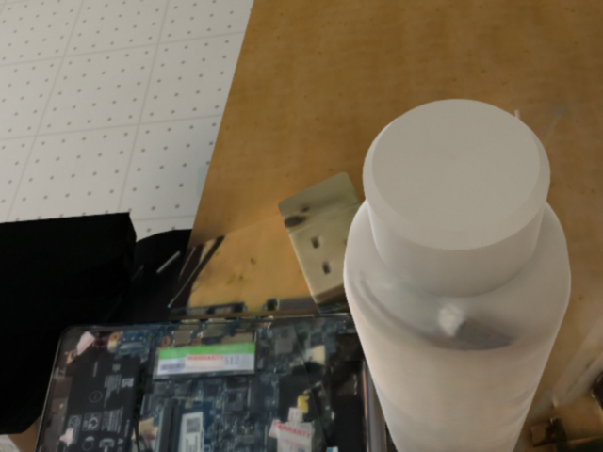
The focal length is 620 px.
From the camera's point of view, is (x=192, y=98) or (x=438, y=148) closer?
(x=438, y=148)

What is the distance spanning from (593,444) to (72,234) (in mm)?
600

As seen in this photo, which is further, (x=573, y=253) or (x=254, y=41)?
(x=254, y=41)

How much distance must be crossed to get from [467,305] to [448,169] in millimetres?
41

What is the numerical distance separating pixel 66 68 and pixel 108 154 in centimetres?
41.7

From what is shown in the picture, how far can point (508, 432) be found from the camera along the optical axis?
26.5 centimetres

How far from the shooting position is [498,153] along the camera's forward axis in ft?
0.514

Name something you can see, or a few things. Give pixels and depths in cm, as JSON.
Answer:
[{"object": "white tall bottle", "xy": [428, 369], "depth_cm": 19.0}]

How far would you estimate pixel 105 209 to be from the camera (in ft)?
4.998

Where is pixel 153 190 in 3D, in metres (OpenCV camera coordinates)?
(-0.367, -0.087, 1.524)

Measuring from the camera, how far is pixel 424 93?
1.700 ft

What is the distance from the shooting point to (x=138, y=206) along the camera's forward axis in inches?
59.29

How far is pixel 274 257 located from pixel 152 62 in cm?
146.5

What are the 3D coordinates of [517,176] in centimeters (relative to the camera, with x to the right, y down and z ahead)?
(5.4, -1.2, 15.3)

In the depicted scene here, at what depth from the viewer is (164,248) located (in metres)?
0.936

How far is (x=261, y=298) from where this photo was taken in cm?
44.9

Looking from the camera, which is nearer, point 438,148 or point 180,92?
point 438,148

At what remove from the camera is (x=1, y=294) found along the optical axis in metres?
0.699
